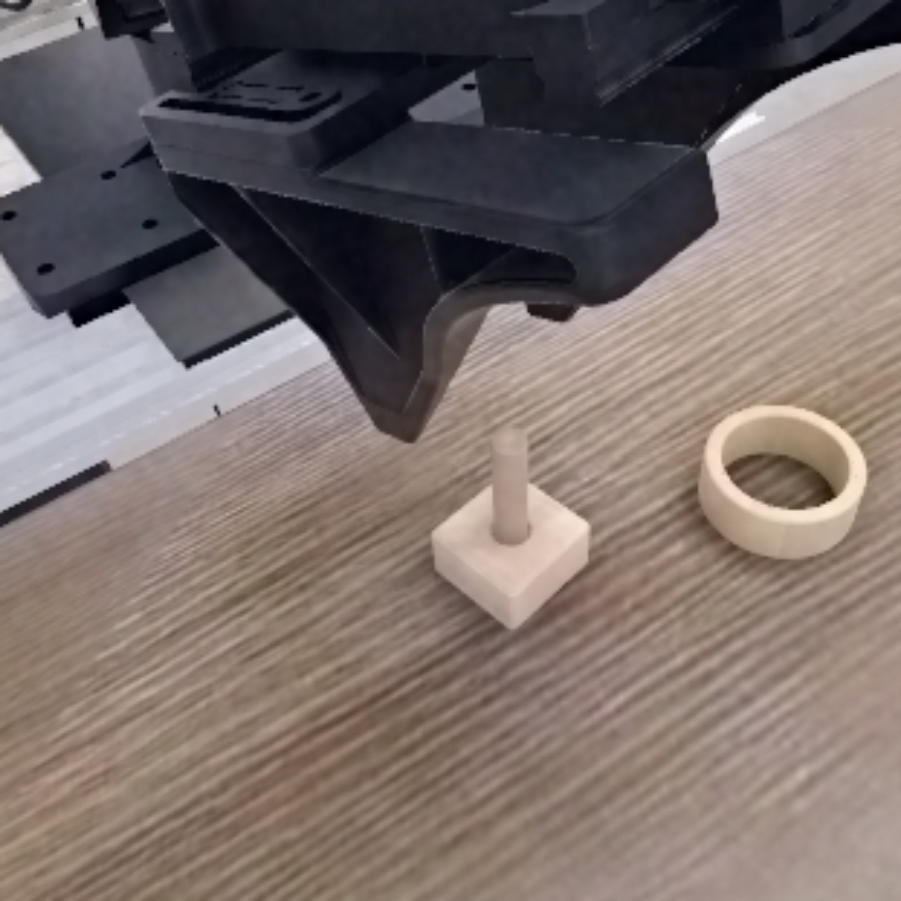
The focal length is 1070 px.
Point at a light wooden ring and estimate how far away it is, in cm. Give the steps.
Pixel: (815, 534)
Edge pixels: (704, 456), (857, 507)
Span in the image = √((857 − 704)² + (507 − 456)²) = 161 px
True span ≈ 3.9 cm
Distance from the camera = focal length × true span / span in the image = 1070 × 3.9 / 161 = 25.9 cm
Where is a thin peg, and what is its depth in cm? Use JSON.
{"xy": [508, 491], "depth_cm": 25.3}
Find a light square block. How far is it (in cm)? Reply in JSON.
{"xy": [531, 577], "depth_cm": 26.1}
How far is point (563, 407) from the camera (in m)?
0.320
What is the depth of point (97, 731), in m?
0.260
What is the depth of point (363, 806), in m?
0.241
